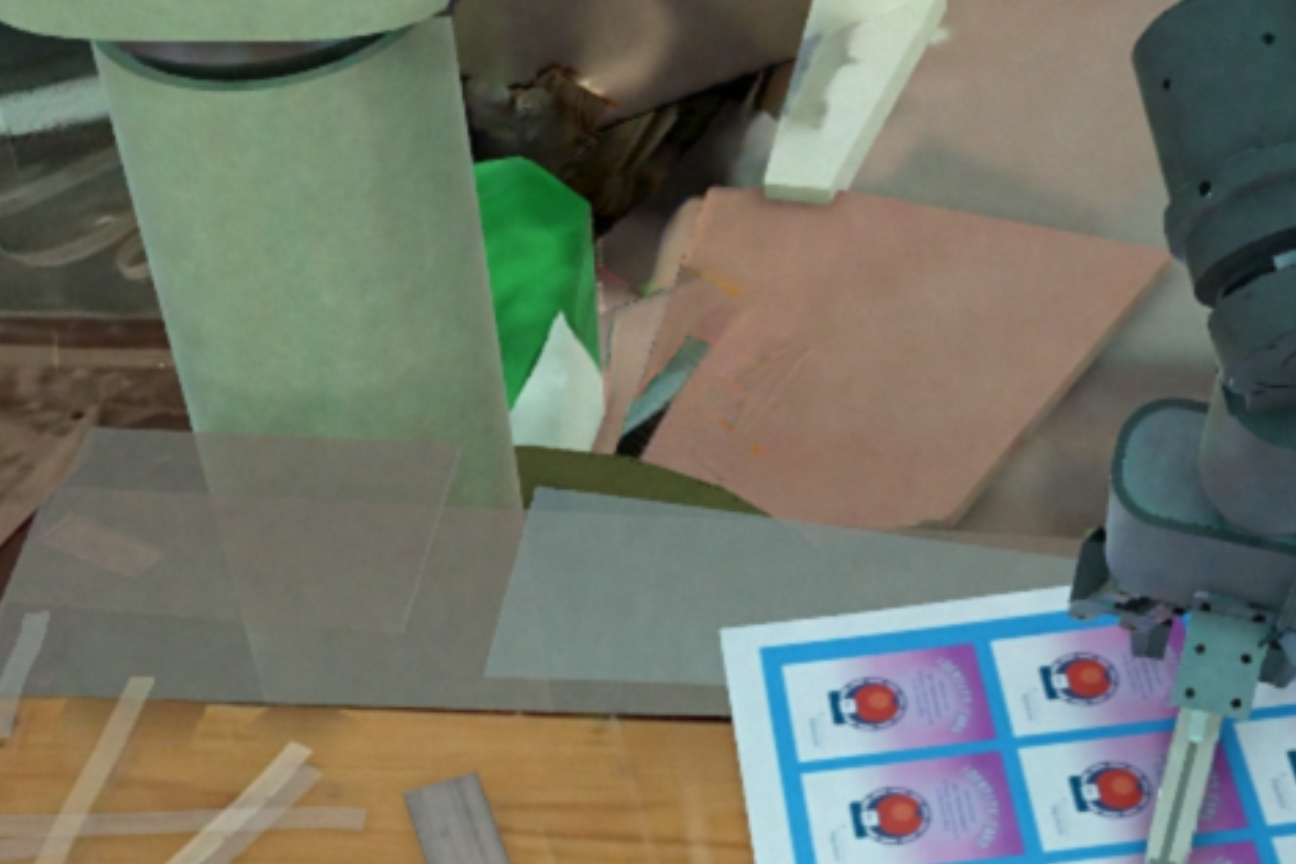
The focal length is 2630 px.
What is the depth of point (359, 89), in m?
1.11
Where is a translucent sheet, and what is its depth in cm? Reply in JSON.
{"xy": [199, 524], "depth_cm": 115.2}
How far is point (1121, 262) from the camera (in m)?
2.42
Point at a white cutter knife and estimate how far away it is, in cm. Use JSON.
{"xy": [1179, 785], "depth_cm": 99.8}
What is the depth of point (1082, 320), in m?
2.37
